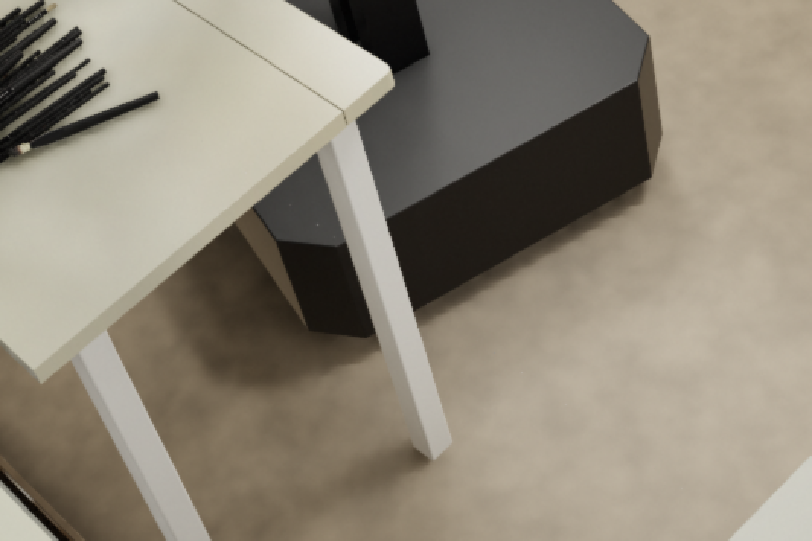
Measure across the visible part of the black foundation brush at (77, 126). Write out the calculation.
True size ≈ 17.8 cm
Edges: (9, 154), (158, 94)
Size in pixels = √((158 − 9)² + (154 − 94)²) = 161 px
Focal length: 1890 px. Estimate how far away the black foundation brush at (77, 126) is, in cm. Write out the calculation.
Distance from the camera = focal length × true size ÷ size in pixels = 1890 × 17.8 ÷ 161 = 209.0 cm
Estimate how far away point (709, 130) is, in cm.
284.8
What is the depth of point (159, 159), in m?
2.053
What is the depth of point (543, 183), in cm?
265.7
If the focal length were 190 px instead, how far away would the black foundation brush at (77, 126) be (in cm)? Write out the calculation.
Distance from the camera = focal length × true size ÷ size in pixels = 190 × 17.8 ÷ 161 = 21.0 cm
